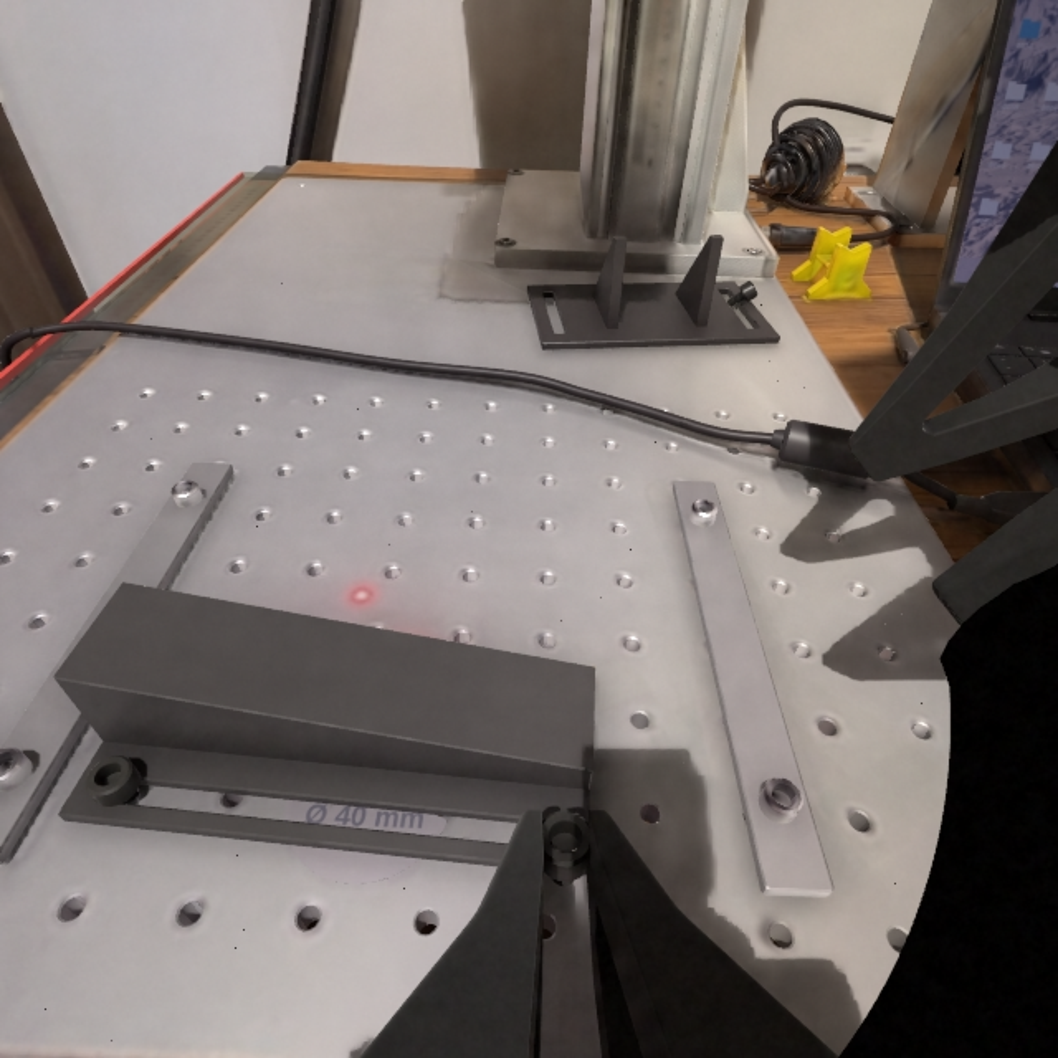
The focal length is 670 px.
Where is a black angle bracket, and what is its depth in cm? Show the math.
Pixel: (301, 676)
Edges: (69, 699), (593, 754)
Size in the image = √((593 - 69)² + (754 - 699)²) = 527 px
Physical size ≈ 12.1 cm
Distance from the camera = focal length · physical size / size in the image = 670 · 12.1 / 527 = 15.4 cm
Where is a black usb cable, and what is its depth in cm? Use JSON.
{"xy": [832, 440], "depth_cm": 24.7}
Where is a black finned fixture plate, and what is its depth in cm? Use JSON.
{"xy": [625, 308], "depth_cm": 35.7}
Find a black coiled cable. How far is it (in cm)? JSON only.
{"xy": [814, 152], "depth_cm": 51.1}
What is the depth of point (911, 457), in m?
0.156
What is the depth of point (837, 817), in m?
0.160
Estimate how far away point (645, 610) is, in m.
0.207
